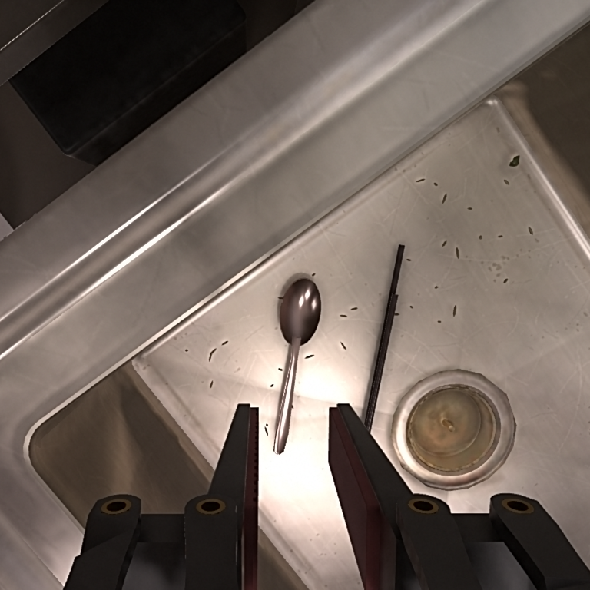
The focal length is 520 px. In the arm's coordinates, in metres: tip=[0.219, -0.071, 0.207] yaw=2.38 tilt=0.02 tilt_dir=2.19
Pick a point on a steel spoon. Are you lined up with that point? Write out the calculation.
Steel spoon: at (302, 313)
Where the gripper would land: (268, 314)
Error right in the image ≈ 0.030 m
Error up in the image ≈ 0.001 m
Image right, in the arm's axes = (cos(yaw), sin(yaw)) = (cos(2.38), sin(2.38)) = (-0.724, 0.690)
Image up, in the arm's axes = (-sin(yaw), cos(yaw)) = (-0.690, -0.724)
Move = error right × image right + error up × image up = 0.030 × (-0.724, 0.690) + 0.001 × (-0.690, -0.724) = (-0.022, 0.020) m
Target = tip + move = (0.219, -0.071) + (-0.022, 0.020) = (0.197, -0.051) m
Distance to move = √((-0.022)² + 0.020²) = 0.030 m
Lined up (within 0.02 m)? 0.030 ≥ 0.02, so no
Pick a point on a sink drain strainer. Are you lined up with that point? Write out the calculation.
Sink drain strainer: at (437, 432)
Where the gripper would land: (268, 314)
Error right in the image ≈ 0.163 m
Error up in the image ≈ -0.120 m
Image right, in the arm's axes = (cos(yaw), sin(yaw)) = (cos(2.38), sin(2.38)) = (-0.724, 0.690)
Image up, in the arm's axes = (-sin(yaw), cos(yaw)) = (-0.690, -0.724)
Move = error right × image right + error up × image up = 0.163 × (-0.724, 0.690) + (-0.120) × (-0.690, -0.724) = (-0.035, 0.199) m
Target = tip + move = (0.219, -0.071) + (-0.035, 0.199) = (0.184, 0.128) m
Distance to move = √((-0.035)² + 0.199²) = 0.202 m
Lined up (within 0.02 m)? 0.202 ≥ 0.02, so no
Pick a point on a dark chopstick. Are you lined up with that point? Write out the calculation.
Dark chopstick: at (392, 304)
Where the gripper would land: (268, 314)
Error right in the image ≈ 0.106 m
Error up in the image ≈ 0.010 m
Image right, in the arm's axes = (cos(yaw), sin(yaw)) = (cos(2.38), sin(2.38)) = (-0.724, 0.690)
Image up, in the arm's axes = (-sin(yaw), cos(yaw)) = (-0.690, -0.724)
Move = error right × image right + error up × image up = 0.106 × (-0.724, 0.690) + 0.010 × (-0.690, -0.724) = (-0.084, 0.066) m
Target = tip + move = (0.219, -0.071) + (-0.084, 0.066) = (0.135, -0.005) m
Distance to move = √((-0.084)² + 0.066²) = 0.107 m
Lined up (within 0.02 m)? 0.107 ≥ 0.02, so no
